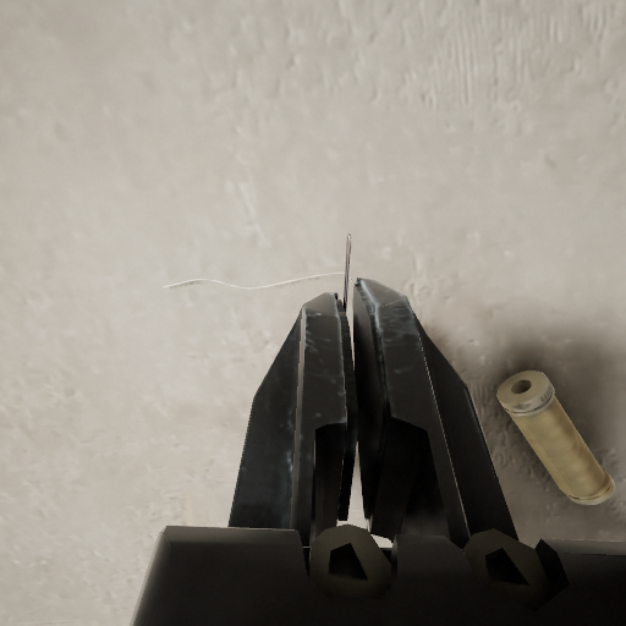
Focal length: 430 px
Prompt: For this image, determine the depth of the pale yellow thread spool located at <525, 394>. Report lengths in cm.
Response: Roughly 15.0 cm.

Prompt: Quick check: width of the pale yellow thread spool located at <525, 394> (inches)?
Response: Roughly 0.6 in.

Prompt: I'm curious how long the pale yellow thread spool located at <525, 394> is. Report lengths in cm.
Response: Roughly 5.4 cm.

